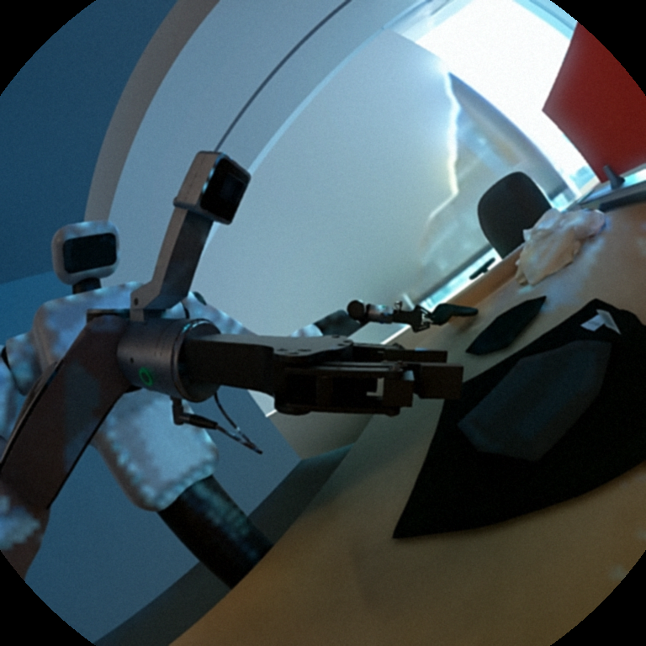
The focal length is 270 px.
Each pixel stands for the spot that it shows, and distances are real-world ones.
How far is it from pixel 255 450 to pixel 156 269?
14.5cm

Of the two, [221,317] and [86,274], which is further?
[221,317]

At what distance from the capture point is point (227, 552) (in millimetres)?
301

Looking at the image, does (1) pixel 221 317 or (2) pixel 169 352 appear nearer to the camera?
(2) pixel 169 352

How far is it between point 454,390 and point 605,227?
821mm

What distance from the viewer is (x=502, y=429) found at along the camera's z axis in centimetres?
22.7

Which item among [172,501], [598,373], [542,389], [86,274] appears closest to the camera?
[598,373]

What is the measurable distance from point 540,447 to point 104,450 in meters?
0.522

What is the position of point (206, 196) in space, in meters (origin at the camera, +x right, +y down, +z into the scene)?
(-0.074, -0.081, 0.150)

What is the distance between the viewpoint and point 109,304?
36.2 centimetres

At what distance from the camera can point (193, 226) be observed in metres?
0.166

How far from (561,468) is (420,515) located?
140 mm

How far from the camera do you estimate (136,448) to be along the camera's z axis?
11.73 inches

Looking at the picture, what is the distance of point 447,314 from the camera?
728 millimetres

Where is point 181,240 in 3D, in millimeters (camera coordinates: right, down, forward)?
(-96, -56, 162)

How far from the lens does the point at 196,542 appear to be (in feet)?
0.965

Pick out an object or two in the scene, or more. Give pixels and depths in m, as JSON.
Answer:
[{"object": "dark grey polygonal sheet", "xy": [517, 413], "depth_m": 0.228}]

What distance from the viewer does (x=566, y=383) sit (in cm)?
19.6
